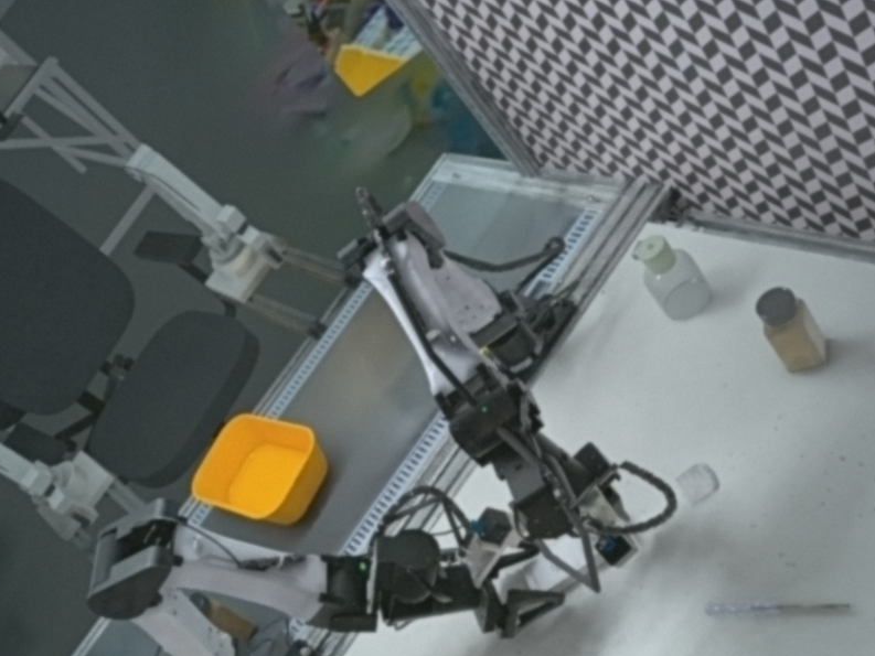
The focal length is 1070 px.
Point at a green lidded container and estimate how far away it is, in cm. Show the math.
Location: (686, 290)
Endpoints: (656, 302), (701, 270)
Apparent span = √((701 - 656)² + (302 - 270)²) = 55 px
Physical span ≈ 6.8 cm
Depth = focal length × physical span / apparent span = 1070 × 6.8 / 55 = 132.3 cm
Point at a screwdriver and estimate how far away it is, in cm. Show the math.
Location: (769, 606)
Endpoints: (704, 609), (849, 605)
Apparent span = √((849 - 704)² + (609 - 605)²) = 145 px
Physical span ≈ 14.6 cm
Depth = focal length × physical span / apparent span = 1070 × 14.6 / 145 = 107.7 cm
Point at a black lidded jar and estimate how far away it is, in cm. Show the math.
Location: (808, 350)
Endpoints: (775, 352), (818, 326)
Apparent span = √((818 - 775)² + (352 - 326)²) = 50 px
Physical span ≈ 5.8 cm
Depth = focal length × physical span / apparent span = 1070 × 5.8 / 50 = 124.1 cm
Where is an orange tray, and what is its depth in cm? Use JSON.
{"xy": [268, 479], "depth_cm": 174.3}
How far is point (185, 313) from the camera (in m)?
2.843
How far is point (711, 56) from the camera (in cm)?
121.5
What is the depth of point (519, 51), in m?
1.465
